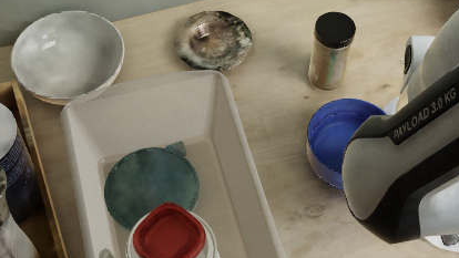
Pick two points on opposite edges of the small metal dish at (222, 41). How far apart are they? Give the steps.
Real size ~ 10.3 cm
Edge pixels: (174, 41), (251, 41)
Size in pixels = 251 - 174 = 77 px
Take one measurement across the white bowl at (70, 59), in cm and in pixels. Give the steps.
Real size ~ 14.2 cm
Edge pixels: (15, 77), (119, 32)
Size in pixels = sqrt((119 - 15)**2 + (77 - 32)**2) = 113 px
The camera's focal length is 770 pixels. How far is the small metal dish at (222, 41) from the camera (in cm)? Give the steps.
Distance = focal length * real size / size in pixels = 770 * 10.3 / 77 = 103.0 cm
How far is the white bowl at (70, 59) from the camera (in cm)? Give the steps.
Distance = focal length * real size / size in pixels = 770 * 14.2 / 113 = 96.8 cm
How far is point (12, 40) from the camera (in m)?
1.035
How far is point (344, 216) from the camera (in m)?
0.895
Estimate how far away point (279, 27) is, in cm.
106.4
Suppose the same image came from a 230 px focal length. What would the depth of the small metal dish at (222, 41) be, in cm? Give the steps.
Distance = focal length * real size / size in pixels = 230 * 10.3 / 77 = 30.8 cm
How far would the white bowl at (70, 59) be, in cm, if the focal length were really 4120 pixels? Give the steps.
Distance = focal length * real size / size in pixels = 4120 * 14.2 / 113 = 517.7 cm
